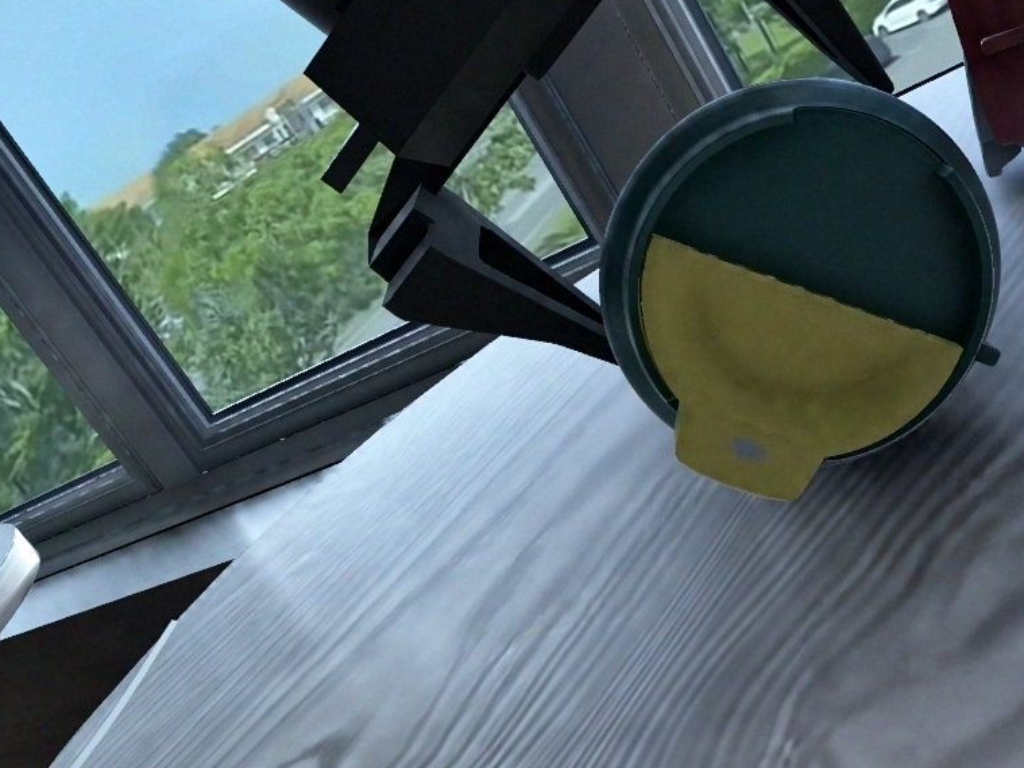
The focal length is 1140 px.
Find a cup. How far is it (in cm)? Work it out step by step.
Location: (822, 309)
Endpoints: (626, 377), (973, 169)
Size in the image = sqrt((973 - 626)**2 + (377 - 169)**2) = 405 px
Real size ~ 8.5 cm
Depth = focal length * real size / size in the image = 1140 * 8.5 / 405 = 23.9 cm
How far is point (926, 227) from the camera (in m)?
0.239
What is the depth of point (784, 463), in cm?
24.2
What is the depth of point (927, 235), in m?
0.239
